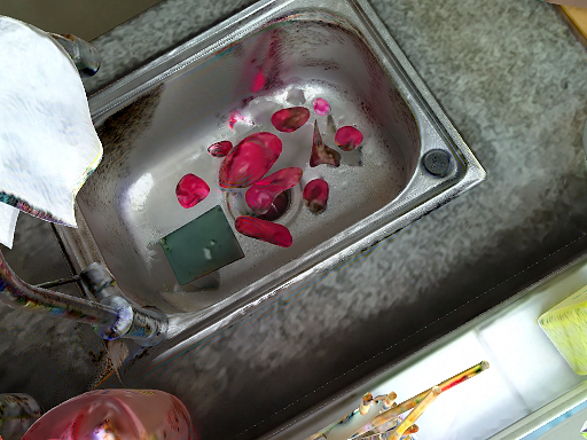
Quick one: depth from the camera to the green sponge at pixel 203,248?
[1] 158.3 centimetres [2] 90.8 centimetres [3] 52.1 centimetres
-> 2
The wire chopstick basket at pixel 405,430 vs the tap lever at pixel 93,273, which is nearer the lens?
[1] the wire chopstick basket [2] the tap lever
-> 1
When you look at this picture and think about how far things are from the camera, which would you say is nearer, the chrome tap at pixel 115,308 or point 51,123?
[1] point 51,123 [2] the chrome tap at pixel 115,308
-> 1
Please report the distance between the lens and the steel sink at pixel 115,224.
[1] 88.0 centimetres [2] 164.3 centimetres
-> 1
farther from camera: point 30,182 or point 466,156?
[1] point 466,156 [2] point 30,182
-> 1
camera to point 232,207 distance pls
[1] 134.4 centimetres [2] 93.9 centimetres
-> 2
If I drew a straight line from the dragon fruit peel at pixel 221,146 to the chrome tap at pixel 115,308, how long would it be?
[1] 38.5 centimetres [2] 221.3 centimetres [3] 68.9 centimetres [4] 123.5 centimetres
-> 1
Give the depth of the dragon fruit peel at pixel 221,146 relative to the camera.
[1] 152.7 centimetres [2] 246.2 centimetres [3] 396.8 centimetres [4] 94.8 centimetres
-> 4
